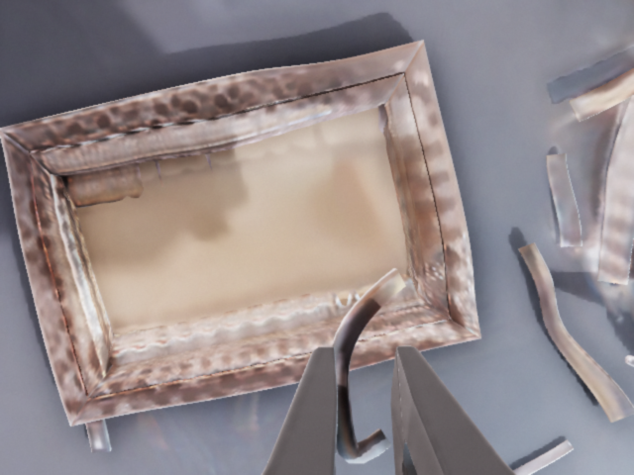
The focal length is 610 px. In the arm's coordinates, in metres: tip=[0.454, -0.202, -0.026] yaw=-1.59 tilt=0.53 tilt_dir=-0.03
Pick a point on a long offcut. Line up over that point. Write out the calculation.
Long offcut: pixel (596, 377)
Going straight down, the gripper lands at: (350, 324)
Gap right in the image ~ 0.058 m
Gap up in the image ~ -0.014 m
Image right, in the arm's axes = (cos(yaw), sin(yaw)) = (cos(-1.59), sin(-1.59)) = (-0.019, -1.000)
Image up, in the arm's axes = (-sin(yaw), cos(yaw)) = (1.000, -0.019)
Move = gap right * image right + gap up * image up = 0.058 * (-0.019, -1.000) + (-0.014) * (1.000, -0.019) = (-0.015, -0.058) m
Goal = tip + move = (0.454, -0.202) + (-0.015, -0.058) = (0.439, -0.260) m
Distance to move = sqrt((-0.015)**2 + (-0.058)**2) = 0.060 m
Lined up before moving (within 0.02 m)? 0.060 >= 0.02, so no
